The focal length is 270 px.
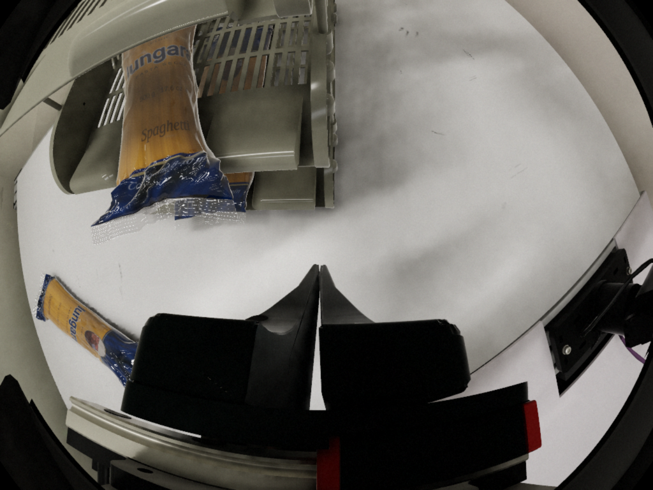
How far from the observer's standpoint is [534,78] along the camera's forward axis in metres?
0.265

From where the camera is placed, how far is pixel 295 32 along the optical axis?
28.7cm

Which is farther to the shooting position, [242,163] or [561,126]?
[561,126]

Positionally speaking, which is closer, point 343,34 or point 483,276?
point 483,276

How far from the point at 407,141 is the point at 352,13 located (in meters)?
0.232

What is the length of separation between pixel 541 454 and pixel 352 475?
453mm

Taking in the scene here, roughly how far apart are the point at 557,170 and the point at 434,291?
241 mm

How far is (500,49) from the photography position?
0.893 ft

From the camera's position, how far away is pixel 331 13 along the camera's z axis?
24.0 centimetres

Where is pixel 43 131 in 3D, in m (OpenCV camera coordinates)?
(-0.642, -0.257, 0.327)

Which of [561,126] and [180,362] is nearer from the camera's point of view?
[180,362]

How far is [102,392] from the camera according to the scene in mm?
264

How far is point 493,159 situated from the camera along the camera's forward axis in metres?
0.259

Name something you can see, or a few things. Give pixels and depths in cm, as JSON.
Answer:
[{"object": "pasta bag", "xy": [94, 341], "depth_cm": 23.4}]

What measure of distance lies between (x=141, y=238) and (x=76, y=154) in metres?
0.137

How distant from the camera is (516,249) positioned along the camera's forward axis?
0.249 metres

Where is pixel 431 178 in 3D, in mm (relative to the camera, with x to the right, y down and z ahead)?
(110, -69, 262)

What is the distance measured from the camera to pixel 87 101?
160mm
